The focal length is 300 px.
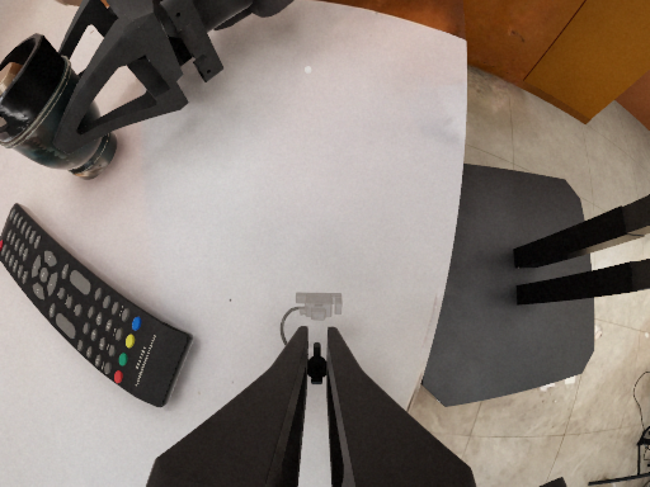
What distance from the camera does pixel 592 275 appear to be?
1.262 ft

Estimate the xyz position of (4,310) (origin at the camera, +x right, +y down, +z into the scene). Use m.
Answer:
(-0.265, 0.055, 0.137)

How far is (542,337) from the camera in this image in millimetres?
606

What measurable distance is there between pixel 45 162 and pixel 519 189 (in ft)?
3.027

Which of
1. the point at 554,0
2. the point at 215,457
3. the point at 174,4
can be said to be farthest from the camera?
the point at 554,0

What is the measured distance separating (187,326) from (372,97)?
181 millimetres

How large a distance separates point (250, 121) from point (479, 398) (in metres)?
0.730

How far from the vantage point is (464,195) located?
68.4cm

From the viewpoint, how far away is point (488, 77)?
3.615 feet

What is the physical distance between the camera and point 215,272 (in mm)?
151

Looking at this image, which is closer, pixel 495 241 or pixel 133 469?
pixel 133 469

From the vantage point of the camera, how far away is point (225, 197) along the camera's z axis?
161mm

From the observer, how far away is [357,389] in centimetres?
6.1

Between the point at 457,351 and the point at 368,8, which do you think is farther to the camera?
the point at 457,351

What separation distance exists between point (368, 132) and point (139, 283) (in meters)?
0.165

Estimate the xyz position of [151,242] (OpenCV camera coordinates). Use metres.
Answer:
(-0.102, 0.000, 0.154)

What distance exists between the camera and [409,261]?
0.156 metres

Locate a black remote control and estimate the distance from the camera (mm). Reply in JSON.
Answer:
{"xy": [107, 310], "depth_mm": 126}
